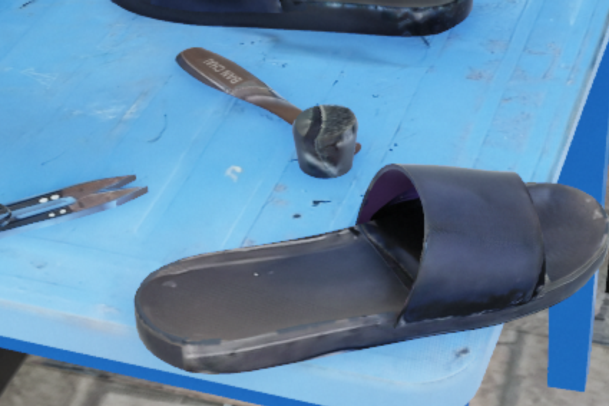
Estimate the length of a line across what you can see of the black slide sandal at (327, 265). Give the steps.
Actual span: about 28.5 cm
Edges: (134, 302), (607, 213)
Span in pixels = sqrt((607 - 134)^2 + (302 - 213)^2) = 481 px
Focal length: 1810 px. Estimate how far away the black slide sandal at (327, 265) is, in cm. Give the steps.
Depth = focal length * actual span / span in pixels = 1810 * 28.5 / 481 = 107.2 cm
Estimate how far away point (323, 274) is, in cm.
102.6
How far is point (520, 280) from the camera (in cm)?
100.0
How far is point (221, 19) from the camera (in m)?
1.275
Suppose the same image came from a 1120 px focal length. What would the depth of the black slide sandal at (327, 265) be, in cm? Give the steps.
Depth = focal length * actual span / span in pixels = 1120 * 28.5 / 481 = 66.4 cm
